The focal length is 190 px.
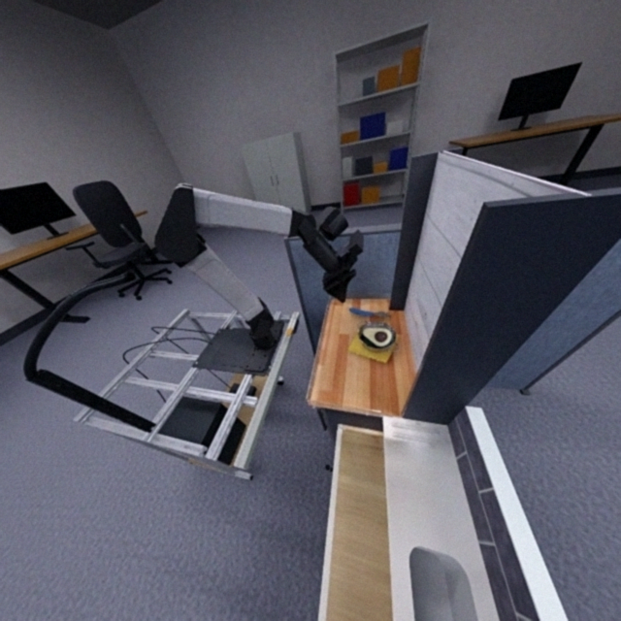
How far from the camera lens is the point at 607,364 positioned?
0.951 m

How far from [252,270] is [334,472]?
88.33 inches

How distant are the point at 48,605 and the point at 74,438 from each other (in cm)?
71.0

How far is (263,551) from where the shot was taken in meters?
0.688

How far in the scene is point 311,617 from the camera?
577 millimetres

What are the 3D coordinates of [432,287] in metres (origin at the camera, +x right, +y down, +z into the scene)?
(0.248, -0.046, 0.387)

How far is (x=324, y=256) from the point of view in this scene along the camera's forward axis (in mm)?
492

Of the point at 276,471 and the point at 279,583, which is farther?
the point at 276,471

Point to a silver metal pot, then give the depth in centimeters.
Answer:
(372, 349), 51.3 centimeters

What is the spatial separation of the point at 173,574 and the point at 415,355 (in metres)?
1.146

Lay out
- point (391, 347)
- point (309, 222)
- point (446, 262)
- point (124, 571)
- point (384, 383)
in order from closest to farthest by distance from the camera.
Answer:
point (446, 262)
point (309, 222)
point (384, 383)
point (391, 347)
point (124, 571)

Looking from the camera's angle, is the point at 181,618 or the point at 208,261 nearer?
the point at 208,261

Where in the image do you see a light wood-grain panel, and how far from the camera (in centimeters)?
(328, 546), 36.8 centimeters

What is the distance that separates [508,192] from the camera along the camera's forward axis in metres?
0.186

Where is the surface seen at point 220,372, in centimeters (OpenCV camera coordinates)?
(-61.5, 42.2, 130.3)

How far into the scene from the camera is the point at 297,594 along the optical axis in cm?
61.1

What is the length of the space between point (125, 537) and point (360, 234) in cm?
145.4

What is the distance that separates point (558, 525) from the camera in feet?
2.055

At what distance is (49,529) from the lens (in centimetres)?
83.3
